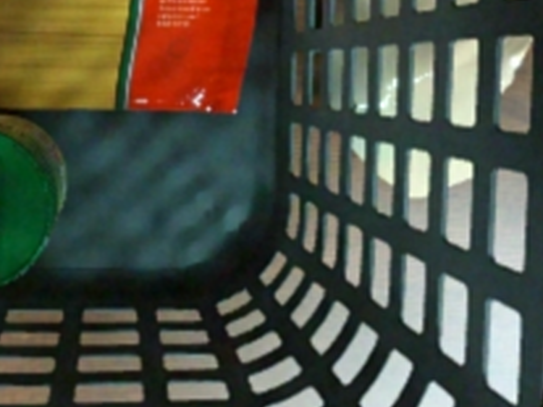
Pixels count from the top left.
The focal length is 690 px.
Query: How far is pixel [536, 237] to pixel [428, 235]?
A. 0.09 meters
B. 0.05 meters
C. 0.18 meters
Result: B
Query: does pixel [124, 11] exceed 0.2 meters in distance from the camera
A. Yes
B. No
Result: A
Query: Estimate how far pixel [124, 11] lies from pixel [405, 214] in the physical scene.
A. 0.25 meters
B. 0.17 meters
C. 0.11 meters
D. 0.38 meters
Result: B
Query: From the camera's point of view, is pixel [342, 298] or pixel [536, 237] farther away?
A. pixel [536, 237]
B. pixel [342, 298]
Result: B
Query: Estimate how far from the lens pixel [512, 158] is.
A. 0.19 meters
B. 0.12 meters
Result: A
